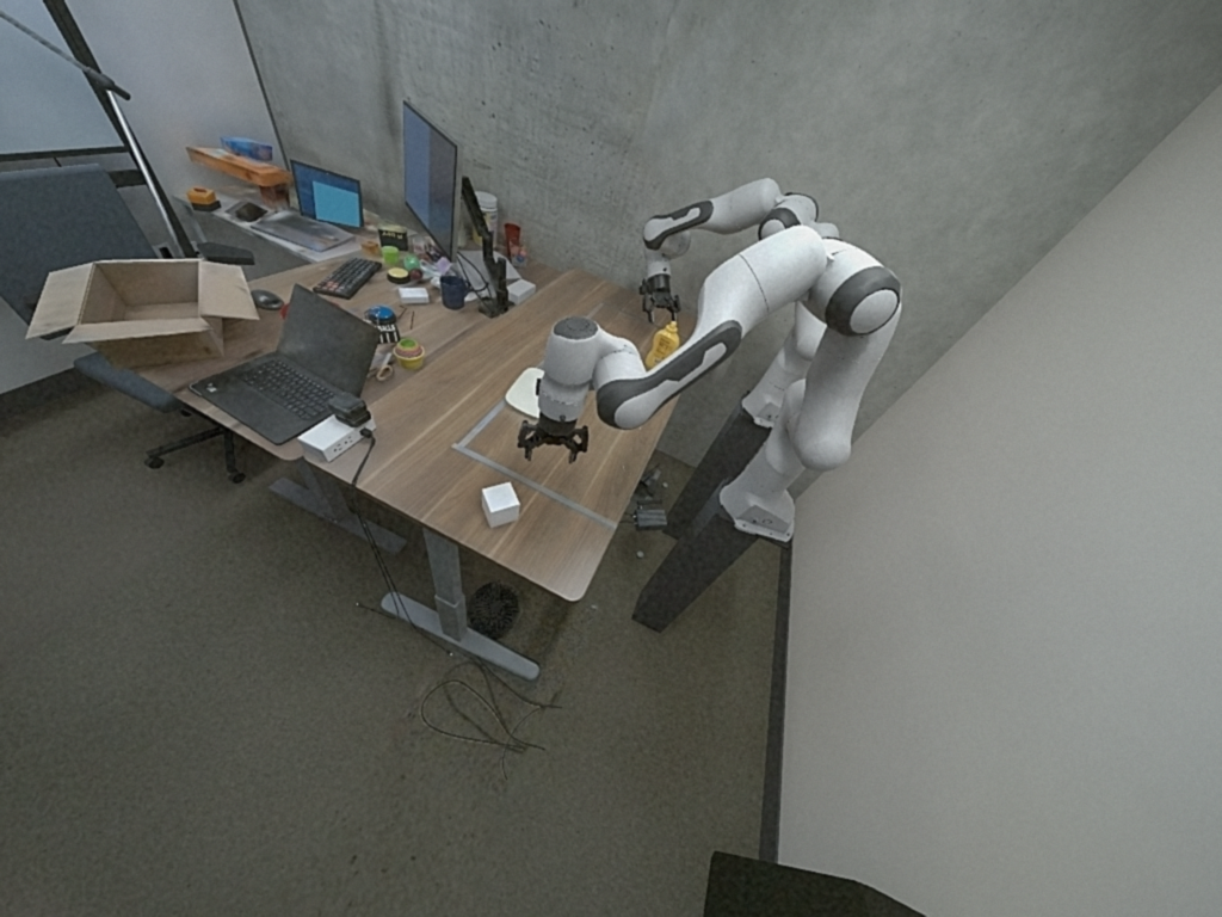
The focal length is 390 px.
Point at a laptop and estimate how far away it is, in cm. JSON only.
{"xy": [323, 350], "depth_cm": 109.6}
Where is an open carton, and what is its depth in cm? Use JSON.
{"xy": [119, 318], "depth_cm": 106.6}
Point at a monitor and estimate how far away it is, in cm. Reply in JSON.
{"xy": [423, 186], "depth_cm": 156.5}
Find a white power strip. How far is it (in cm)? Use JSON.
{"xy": [339, 441], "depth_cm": 89.3}
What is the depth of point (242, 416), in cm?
97.0
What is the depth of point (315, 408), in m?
1.033
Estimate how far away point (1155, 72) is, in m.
0.996
